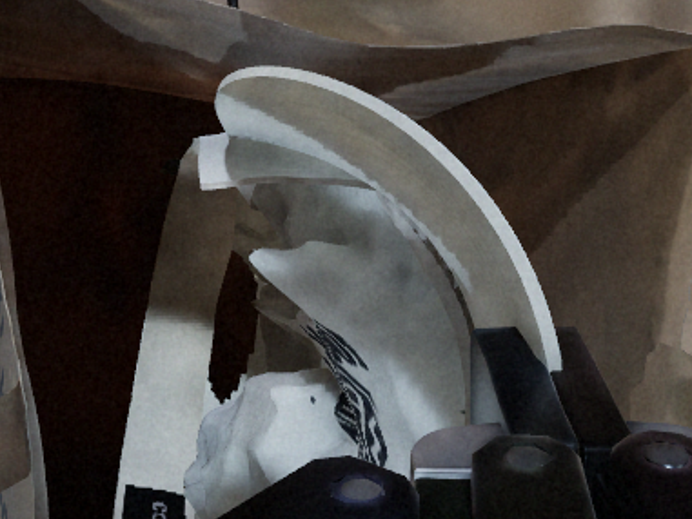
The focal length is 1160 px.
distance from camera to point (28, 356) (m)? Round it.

0.60 m.

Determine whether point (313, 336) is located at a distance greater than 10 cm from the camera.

Yes.

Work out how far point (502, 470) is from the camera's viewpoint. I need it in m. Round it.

0.12 m.

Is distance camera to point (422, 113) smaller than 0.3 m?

No.

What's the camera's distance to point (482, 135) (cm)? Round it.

45 cm.

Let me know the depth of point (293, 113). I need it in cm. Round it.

20 cm.

